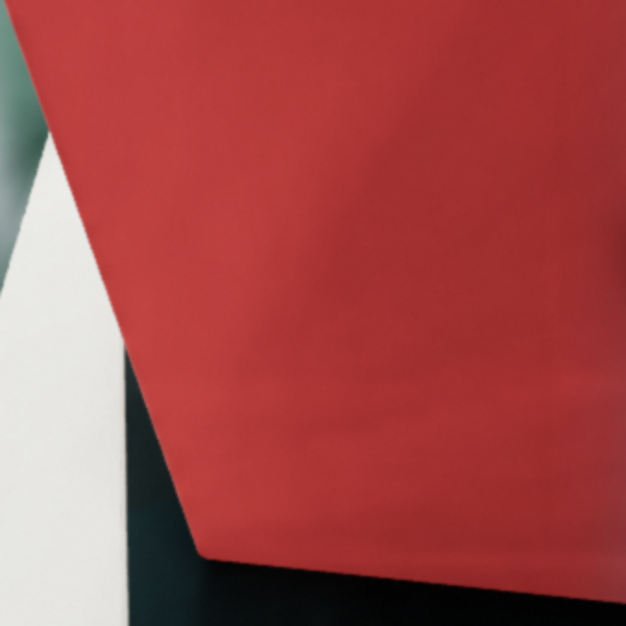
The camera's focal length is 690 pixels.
please estimate depth for the spot at pixel 228,420
Give it in centimeters. Use a full sentence.
Relative to the camera, the spot at pixel 228,420 sits at a depth of 14 cm.

please estimate depth for the spot at pixel 396,473
Give it in centimeters. Use a full sentence.
Relative to the camera, the spot at pixel 396,473 sits at a depth of 13 cm.

please estimate depth for the spot at pixel 183,215
Give it in centimeters. Use a full sentence.
Relative to the camera, the spot at pixel 183,215 sits at a depth of 11 cm.

please estimate depth for the spot at pixel 565,108
Give it in centimeters. Use a full sentence.
Relative to the camera, the spot at pixel 565,108 sits at a depth of 9 cm.

please estimate depth for the spot at pixel 604,141
Give it in centimeters. Use a full sentence.
Relative to the camera, the spot at pixel 604,141 sits at a depth of 9 cm.

please estimate depth for the spot at pixel 144,617
Give it in centimeters. Use a full sentence.
Relative to the camera, the spot at pixel 144,617 sits at a depth of 16 cm.

Depth to the spot at pixel 111,373, please. Give it in centimeters. Use a full sentence.
From where the picture was taken, the spot at pixel 111,373 is about 23 cm away.

How far is the spot at pixel 111,373 located from the spot at pixel 604,141 in centimeters? Use a full sentence.
The estimated distance from the spot at pixel 604,141 to the spot at pixel 111,373 is 18 cm.

